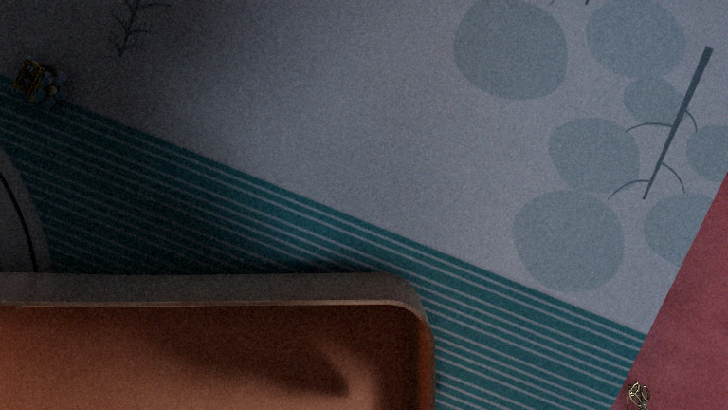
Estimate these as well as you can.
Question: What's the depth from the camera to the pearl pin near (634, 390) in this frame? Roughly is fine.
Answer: Approx. 38 centimeters

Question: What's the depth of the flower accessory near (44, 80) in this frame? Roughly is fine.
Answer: Approx. 23 centimeters

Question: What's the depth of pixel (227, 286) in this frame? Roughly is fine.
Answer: Approx. 23 centimeters

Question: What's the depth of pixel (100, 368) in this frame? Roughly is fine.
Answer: Approx. 25 centimeters

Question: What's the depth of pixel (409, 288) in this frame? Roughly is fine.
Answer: Approx. 24 centimeters

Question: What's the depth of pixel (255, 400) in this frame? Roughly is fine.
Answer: Approx. 25 centimeters

